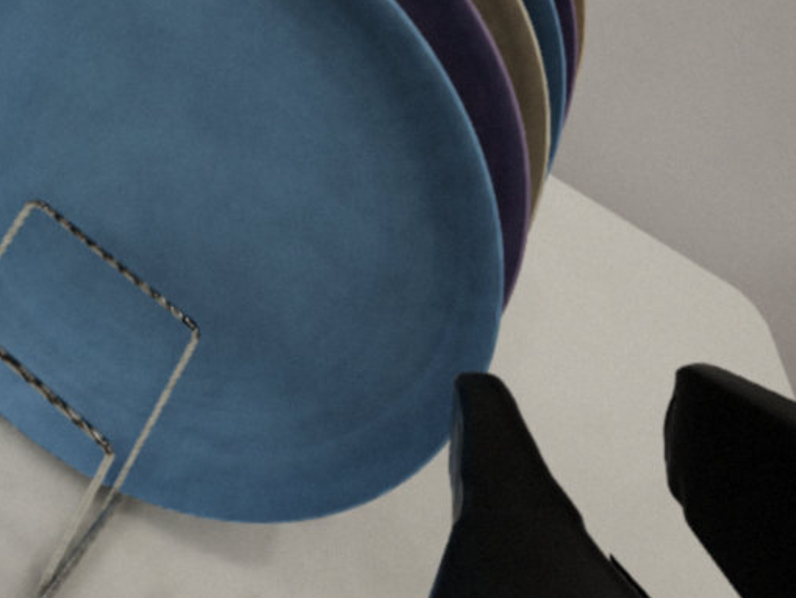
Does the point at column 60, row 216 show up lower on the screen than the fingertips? no
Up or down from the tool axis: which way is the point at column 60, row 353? down
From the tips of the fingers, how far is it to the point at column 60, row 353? 0.192 meters
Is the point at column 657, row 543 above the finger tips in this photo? no
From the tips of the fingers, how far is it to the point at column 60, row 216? 0.133 meters
